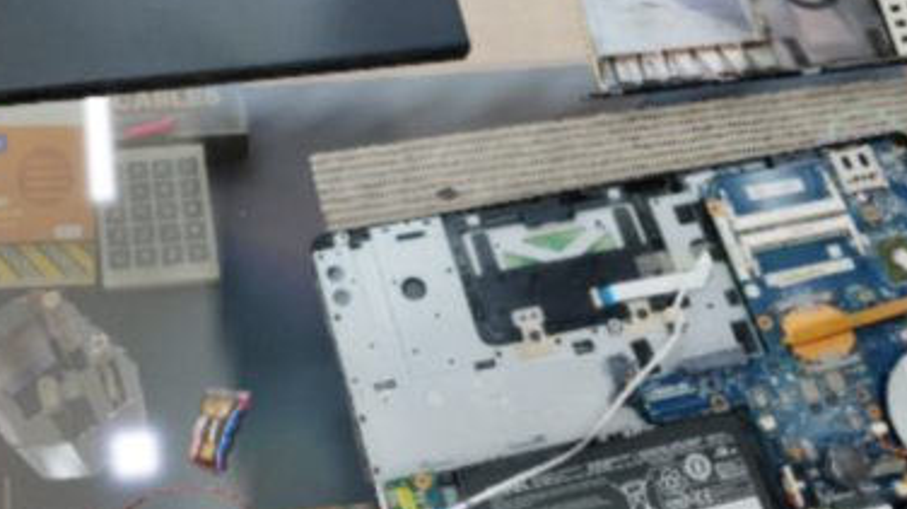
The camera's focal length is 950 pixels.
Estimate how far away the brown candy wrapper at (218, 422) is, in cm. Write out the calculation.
Actual span ≈ 4.4 cm
Edge pixels: (206, 472), (227, 391)
Span in pixels = √((227 − 206)² + (472 − 391)²) = 84 px
Distance = focal length × actual span ÷ span in pixels = 950 × 4.4 ÷ 84 = 49.8 cm
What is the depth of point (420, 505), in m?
0.47
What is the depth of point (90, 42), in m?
0.54
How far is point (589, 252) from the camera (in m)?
0.54
